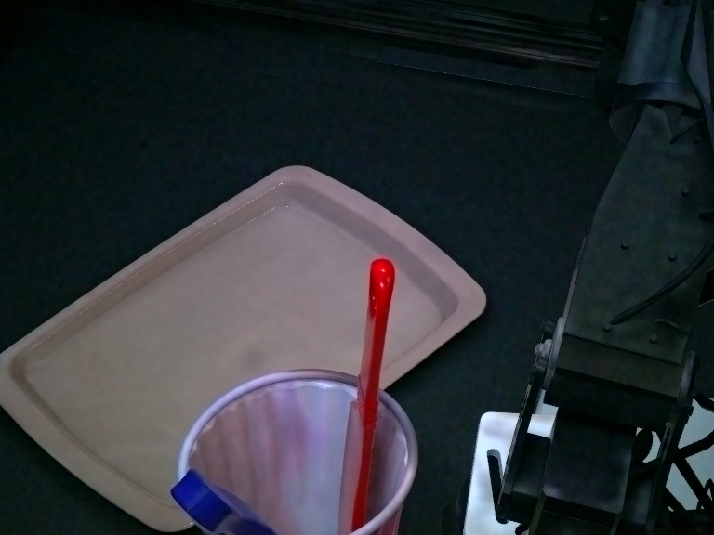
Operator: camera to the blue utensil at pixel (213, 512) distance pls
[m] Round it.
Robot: 1.1
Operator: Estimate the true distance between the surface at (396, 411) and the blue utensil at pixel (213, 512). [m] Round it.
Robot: 0.1
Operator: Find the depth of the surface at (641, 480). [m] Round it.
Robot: 1.0
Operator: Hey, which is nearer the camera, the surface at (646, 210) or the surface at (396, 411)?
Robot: surface at (646, 210)
